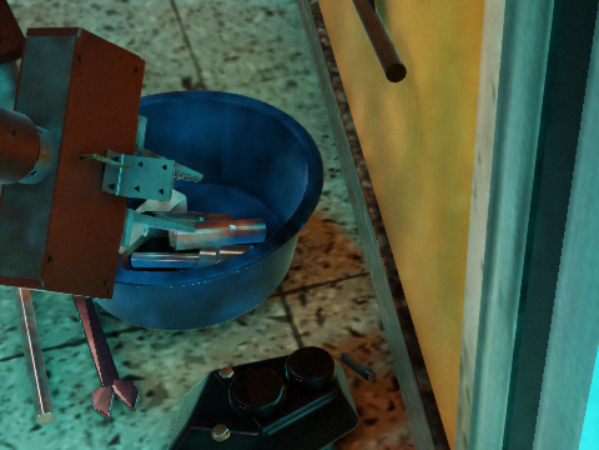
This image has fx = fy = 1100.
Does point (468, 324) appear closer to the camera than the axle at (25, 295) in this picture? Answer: yes
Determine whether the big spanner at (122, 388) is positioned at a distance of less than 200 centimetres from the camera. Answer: yes
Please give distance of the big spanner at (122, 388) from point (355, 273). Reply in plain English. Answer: Roughly 22.1 centimetres in a straight line.
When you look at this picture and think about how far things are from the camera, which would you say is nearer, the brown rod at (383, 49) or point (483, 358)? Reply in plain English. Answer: That's point (483, 358).
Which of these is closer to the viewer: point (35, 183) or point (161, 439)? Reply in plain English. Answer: Going with point (35, 183).
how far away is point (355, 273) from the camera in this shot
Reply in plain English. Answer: Maybe 93.8 centimetres.
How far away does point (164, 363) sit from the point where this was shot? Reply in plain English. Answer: Looks like 87.5 centimetres.
